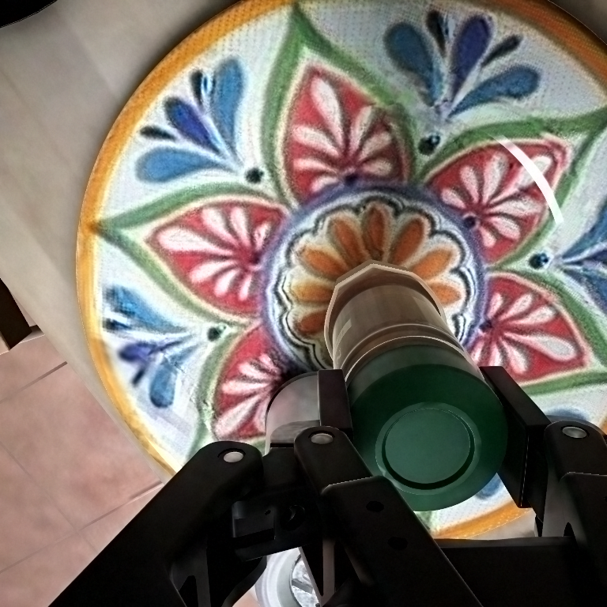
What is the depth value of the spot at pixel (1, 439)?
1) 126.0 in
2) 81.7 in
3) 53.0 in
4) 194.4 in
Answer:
3) 53.0 in
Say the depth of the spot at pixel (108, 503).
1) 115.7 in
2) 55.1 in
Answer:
2) 55.1 in
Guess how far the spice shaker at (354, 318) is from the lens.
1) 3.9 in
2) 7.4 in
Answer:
2) 7.4 in
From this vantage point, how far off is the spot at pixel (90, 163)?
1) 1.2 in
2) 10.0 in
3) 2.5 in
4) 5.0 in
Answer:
2) 10.0 in
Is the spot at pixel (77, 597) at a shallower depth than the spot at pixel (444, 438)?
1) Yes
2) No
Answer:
1) Yes
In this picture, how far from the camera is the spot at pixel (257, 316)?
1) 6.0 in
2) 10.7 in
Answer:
2) 10.7 in
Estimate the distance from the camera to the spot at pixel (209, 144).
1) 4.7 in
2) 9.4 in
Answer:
2) 9.4 in
